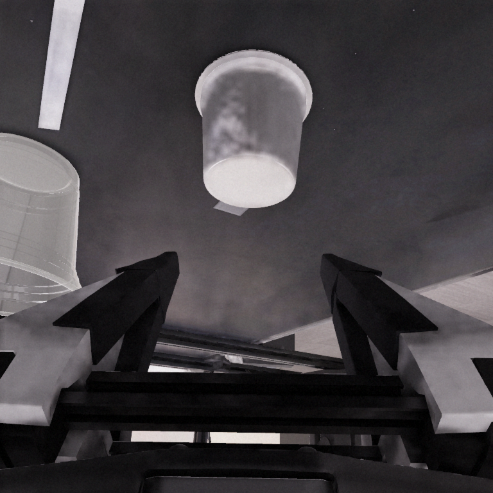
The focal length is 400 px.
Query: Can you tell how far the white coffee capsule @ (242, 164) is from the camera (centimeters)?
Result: 14.1 centimeters
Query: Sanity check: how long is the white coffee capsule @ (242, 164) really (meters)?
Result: 0.060 meters
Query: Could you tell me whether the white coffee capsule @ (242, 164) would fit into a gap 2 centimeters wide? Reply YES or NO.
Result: NO
